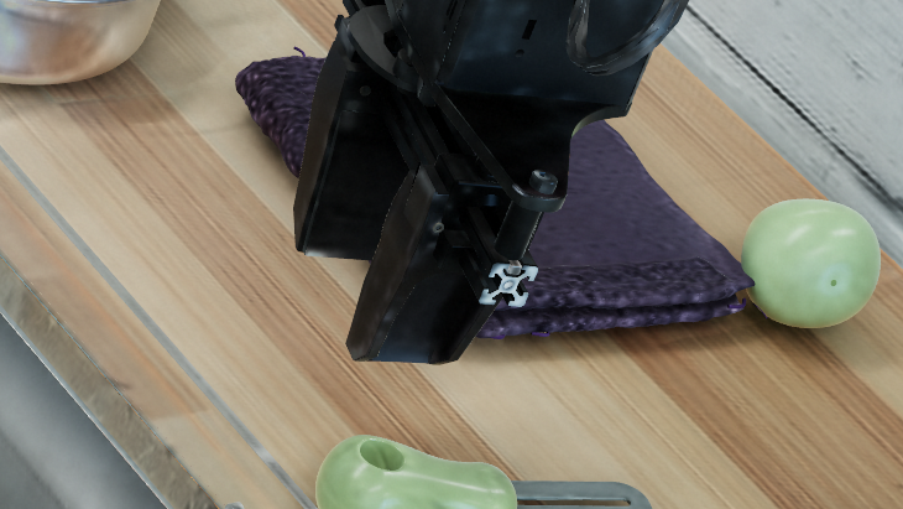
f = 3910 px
Question: What's the green toy pear's width in millimeters?
Answer: approximately 35 millimetres

Question: Find the distance between the green toy pear and the camera. Give it in millimeters.
Answer: approximately 960 millimetres

